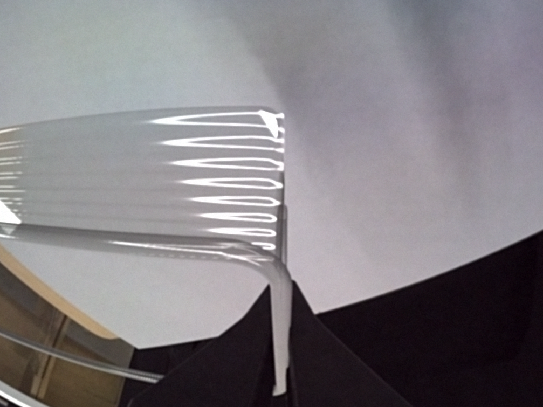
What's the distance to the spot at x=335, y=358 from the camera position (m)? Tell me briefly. Depth: 0.056 meters.
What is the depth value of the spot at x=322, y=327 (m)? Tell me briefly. Roughly 0.071 meters from the viewpoint.
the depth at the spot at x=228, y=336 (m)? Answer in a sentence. Its depth is about 0.066 meters.
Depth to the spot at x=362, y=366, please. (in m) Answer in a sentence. The camera is 0.053 meters from the spot at x=362, y=366.
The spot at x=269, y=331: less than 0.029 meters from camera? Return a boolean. false
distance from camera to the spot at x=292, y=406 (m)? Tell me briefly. Estimated at 0.081 meters.
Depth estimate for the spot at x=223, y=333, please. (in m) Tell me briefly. 0.067 meters.
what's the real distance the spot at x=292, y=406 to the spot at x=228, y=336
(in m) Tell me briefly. Looks like 0.039 meters.
